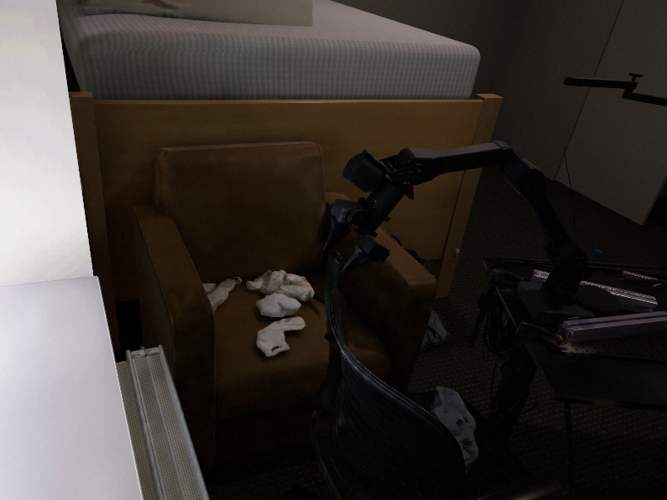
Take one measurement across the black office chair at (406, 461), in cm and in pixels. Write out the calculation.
Real size ~ 56.1 cm
Opposite edges: (313, 444), (566, 491)
Apparent size = sqrt((566 - 313)**2 + (491 - 444)**2) = 257 px
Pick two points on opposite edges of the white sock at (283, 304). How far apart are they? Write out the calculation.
Real size ~ 14.7 cm
Opposite edges: (256, 304), (301, 304)
Apparent size = 301 - 256 = 45 px
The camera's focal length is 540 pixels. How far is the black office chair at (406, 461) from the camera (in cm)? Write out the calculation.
Distance from the camera = focal length * real size / apparent size = 540 * 56.1 / 257 = 117.9 cm
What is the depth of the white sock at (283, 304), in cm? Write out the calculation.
Distance from the camera = focal length * real size / apparent size = 540 * 14.7 / 45 = 176.4 cm
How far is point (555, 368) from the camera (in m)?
1.196
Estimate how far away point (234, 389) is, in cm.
151.8
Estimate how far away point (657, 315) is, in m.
1.332
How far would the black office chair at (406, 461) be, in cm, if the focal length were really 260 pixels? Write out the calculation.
Distance from the camera = focal length * real size / apparent size = 260 * 56.1 / 257 = 56.8 cm
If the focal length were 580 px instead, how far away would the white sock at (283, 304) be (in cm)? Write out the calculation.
Distance from the camera = focal length * real size / apparent size = 580 * 14.7 / 45 = 189.5 cm
